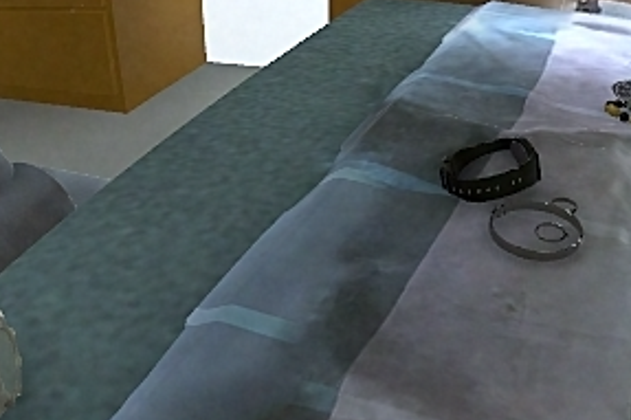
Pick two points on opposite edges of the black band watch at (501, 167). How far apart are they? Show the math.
True span: about 6.8 cm
Edge pixels: (442, 184), (538, 157)
Apparent span = sqrt((538 - 442)^2 + (184 - 157)^2) = 100 px
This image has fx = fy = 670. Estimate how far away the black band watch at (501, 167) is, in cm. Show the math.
Distance from the camera = focal length * true span / apparent span = 670 * 6.8 / 100 = 45.6 cm
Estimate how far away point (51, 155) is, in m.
1.527
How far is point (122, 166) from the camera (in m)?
1.485
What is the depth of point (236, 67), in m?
2.058
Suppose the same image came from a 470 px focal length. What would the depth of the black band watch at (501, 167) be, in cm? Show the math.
Distance from the camera = focal length * true span / apparent span = 470 * 6.8 / 100 = 32.0 cm
